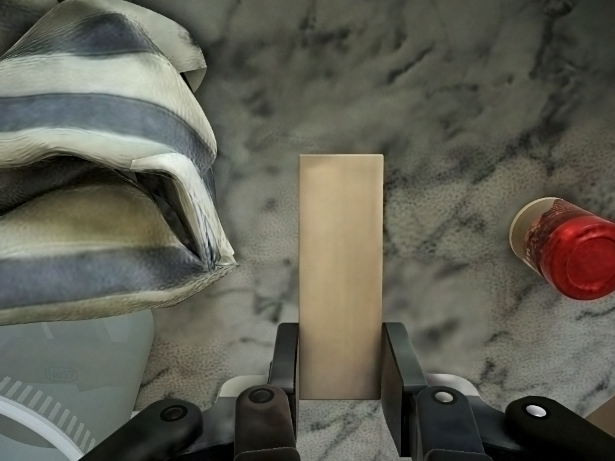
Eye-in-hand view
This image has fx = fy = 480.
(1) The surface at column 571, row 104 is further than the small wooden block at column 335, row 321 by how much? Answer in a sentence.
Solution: Along the viewing axis, the surface at column 571, row 104 lies beyond the small wooden block at column 335, row 321 by 0.126 m.
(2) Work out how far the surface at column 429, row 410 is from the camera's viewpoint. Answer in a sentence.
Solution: The estimated depth of the surface at column 429, row 410 from the camera is 0.104 m.
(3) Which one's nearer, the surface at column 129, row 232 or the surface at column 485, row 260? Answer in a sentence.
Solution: Comparing the surface at column 129, row 232 with the surface at column 485, row 260, the nearer to the camera is the surface at column 129, row 232.
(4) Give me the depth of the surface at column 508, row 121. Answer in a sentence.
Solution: In camera coordinates, the surface at column 508, row 121 has a depth of 0.275 m.
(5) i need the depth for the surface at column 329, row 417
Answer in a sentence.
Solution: In this image, the depth of the surface at column 329, row 417 is roughly 0.339 m.
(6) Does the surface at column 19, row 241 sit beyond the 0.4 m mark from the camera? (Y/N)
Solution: N
